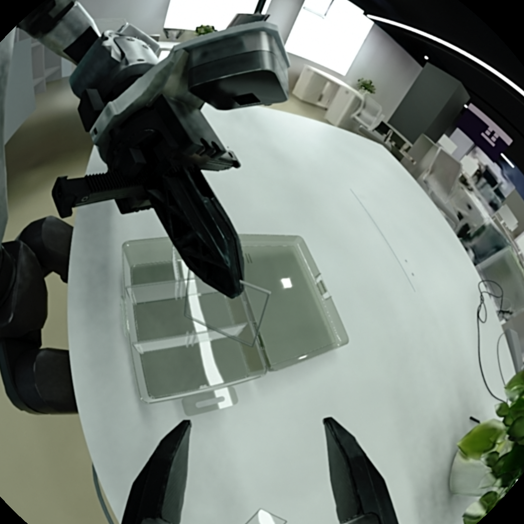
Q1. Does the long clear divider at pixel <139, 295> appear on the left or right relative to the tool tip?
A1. left

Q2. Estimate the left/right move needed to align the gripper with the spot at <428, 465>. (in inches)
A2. right by 11.5 in

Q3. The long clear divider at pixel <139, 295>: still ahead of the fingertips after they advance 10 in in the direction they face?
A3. no

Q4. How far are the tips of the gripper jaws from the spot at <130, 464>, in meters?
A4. 0.173 m

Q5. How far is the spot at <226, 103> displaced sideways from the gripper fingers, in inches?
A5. left by 0.6 in

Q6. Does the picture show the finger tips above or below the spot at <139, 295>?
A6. below

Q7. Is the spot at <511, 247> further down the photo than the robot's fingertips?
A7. no

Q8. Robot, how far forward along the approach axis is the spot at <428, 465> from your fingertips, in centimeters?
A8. 1.8 cm

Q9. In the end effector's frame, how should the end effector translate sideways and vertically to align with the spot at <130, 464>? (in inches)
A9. left by 4.7 in, down by 4.9 in

